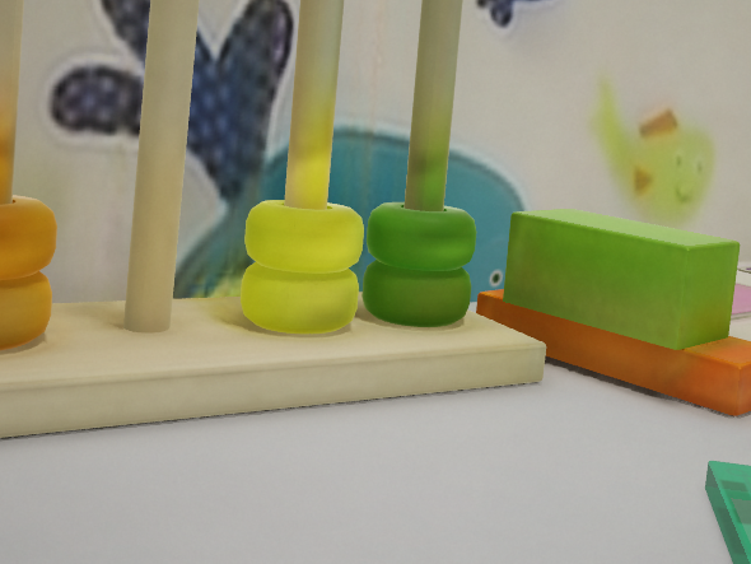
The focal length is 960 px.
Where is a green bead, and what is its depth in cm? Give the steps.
Location: (416, 239)
Edges: (366, 232), (475, 242)
Apparent size = sqrt((475 - 366)**2 + (242 - 232)**2) = 109 px
Real size ~ 2.9 cm
Depth = focal length * real size / apparent size = 960 * 2.9 / 109 = 25.5 cm
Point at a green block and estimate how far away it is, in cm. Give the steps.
Location: (663, 288)
Edges: (506, 256), (732, 300)
Apparent size = sqrt((732 - 506)**2 + (300 - 256)**2) = 230 px
Real size ~ 6.4 cm
Depth = focal length * real size / apparent size = 960 * 6.4 / 230 = 26.7 cm
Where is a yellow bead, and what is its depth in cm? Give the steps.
Location: (339, 302)
Edges: (240, 295), (357, 303)
Apparent size = sqrt((357 - 240)**2 + (303 - 295)**2) = 117 px
Real size ~ 2.9 cm
Depth = focal length * real size / apparent size = 960 * 2.9 / 117 = 23.8 cm
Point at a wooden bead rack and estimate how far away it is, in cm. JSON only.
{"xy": [178, 352], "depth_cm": 21.3}
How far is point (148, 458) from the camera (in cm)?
18.0
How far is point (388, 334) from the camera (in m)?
0.245
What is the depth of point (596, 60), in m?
0.362
